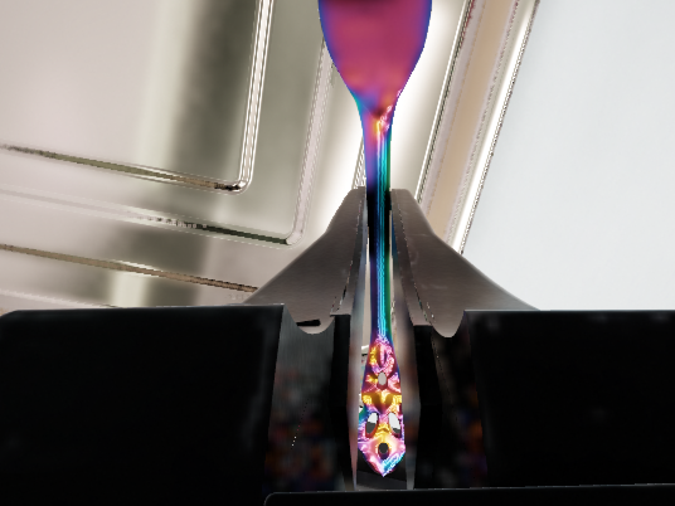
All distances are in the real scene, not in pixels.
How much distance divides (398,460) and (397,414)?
0.062 feet

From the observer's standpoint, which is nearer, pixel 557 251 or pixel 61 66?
pixel 61 66

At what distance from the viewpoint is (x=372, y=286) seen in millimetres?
159

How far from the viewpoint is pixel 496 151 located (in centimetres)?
22.3

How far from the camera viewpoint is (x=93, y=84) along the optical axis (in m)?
0.22

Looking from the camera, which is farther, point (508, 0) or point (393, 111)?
point (508, 0)

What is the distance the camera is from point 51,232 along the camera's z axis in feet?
0.80

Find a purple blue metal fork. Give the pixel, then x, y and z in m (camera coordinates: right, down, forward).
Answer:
(389, 30), at (0.012, -0.052, 0.133)

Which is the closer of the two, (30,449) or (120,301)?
(30,449)

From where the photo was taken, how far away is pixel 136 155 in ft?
0.75

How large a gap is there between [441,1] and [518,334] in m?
0.19

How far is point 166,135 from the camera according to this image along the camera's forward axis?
223 mm

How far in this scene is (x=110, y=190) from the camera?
23.6 centimetres

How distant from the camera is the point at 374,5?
133 mm

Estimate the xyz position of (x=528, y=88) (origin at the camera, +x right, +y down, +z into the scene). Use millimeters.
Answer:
(71, -61, 212)

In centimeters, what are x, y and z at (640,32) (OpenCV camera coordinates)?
(10.9, -7.9, 20.1)

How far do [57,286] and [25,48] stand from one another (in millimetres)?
100

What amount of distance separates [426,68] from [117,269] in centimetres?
15.3
